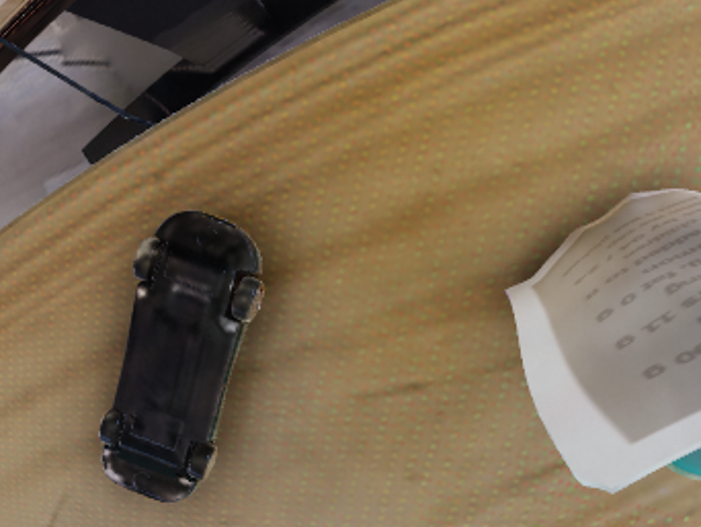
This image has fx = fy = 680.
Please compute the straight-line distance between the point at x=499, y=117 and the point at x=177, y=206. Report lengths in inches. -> Close to 3.2 in.
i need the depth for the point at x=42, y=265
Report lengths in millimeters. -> Maybe 172 mm.
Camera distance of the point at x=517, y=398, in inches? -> 6.4 in from the camera.
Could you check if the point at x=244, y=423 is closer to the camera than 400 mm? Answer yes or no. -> yes
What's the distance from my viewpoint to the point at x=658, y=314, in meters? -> 0.085 m, roughly.
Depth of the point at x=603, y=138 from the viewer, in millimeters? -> Estimated at 153 mm.
